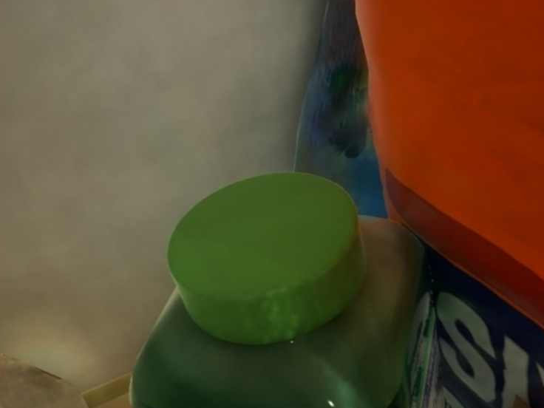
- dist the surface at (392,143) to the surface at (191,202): 21.4 cm
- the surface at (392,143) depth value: 20.3 cm
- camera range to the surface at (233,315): 17.6 cm
